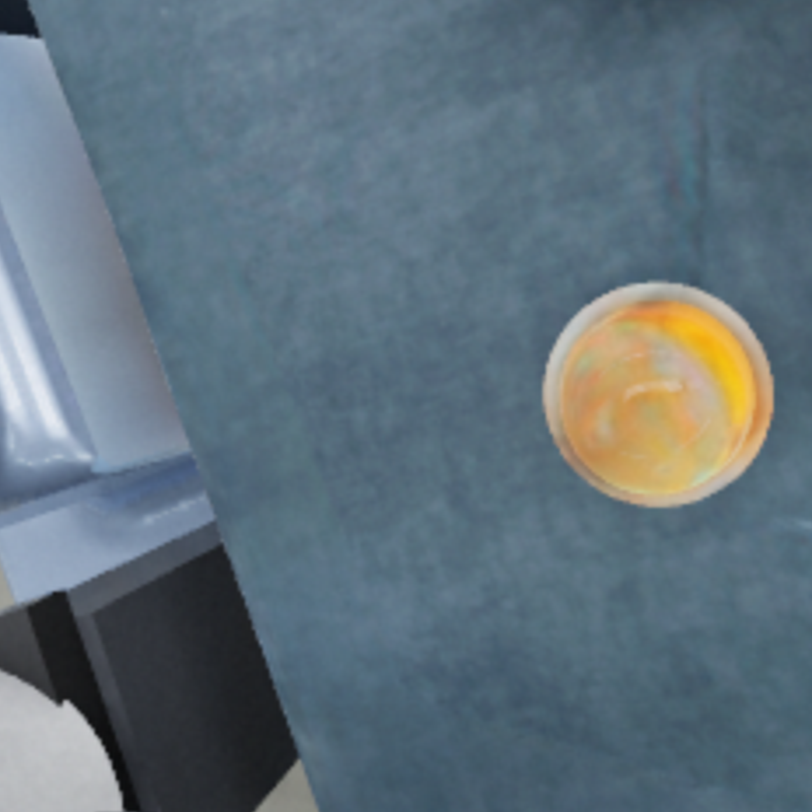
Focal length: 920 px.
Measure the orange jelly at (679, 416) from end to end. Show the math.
Actual span ≈ 9.0 cm
Edges: (577, 315), (738, 475)
Span in pixels = √((738 - 577)² + (475 - 315)²) = 227 px
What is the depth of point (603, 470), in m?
0.33
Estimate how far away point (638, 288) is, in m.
0.37
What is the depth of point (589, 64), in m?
0.37
